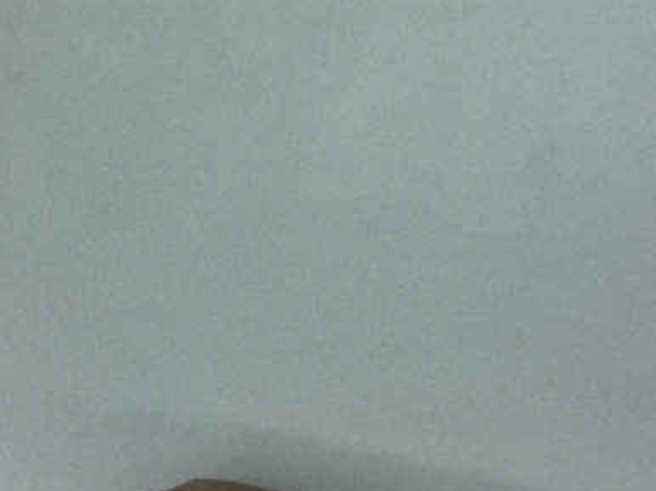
- What distance separates the surface at (26, 101) from the camera? In centimetres, please. Answer in JSON.
- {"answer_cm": 37.1}
- Which sits in front relative to the camera, the surface at (500, 141) or the surface at (233, 289)? Answer in JSON.
- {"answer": "surface at (500, 141)"}
- Guess how far the surface at (604, 204) is from the lens. In centimetres, please. Answer in JSON.
- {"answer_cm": 28.7}
- In the actual world, the surface at (604, 204) is how far from the surface at (233, 289)? In centimetres, please. Answer in JSON.
- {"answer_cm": 10.0}
- Need depth of the surface at (306, 452) from the camera. In centimetres, please. Answer in JSON.
- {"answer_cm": 34.2}
